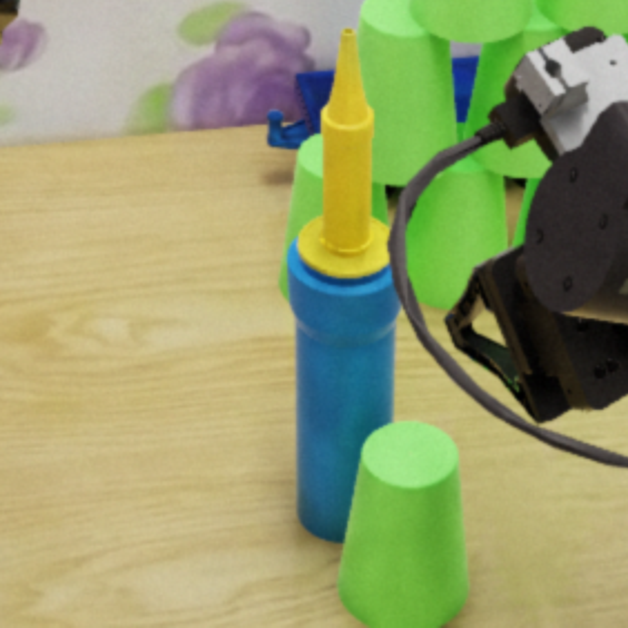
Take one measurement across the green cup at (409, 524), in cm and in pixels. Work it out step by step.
Actual size ≈ 5.2 cm
Endpoints: (347, 524), (462, 524)
Size in pixels = 462 − 347 = 115 px
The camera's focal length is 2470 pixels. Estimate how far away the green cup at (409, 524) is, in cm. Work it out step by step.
Depth = focal length × actual size / size in pixels = 2470 × 5.2 / 115 = 111.7 cm
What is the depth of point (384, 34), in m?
1.195
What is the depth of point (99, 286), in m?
1.296
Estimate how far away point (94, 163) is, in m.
1.376
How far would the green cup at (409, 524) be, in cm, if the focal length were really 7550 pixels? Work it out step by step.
Depth = focal length × actual size / size in pixels = 7550 × 5.2 / 115 = 341.4 cm
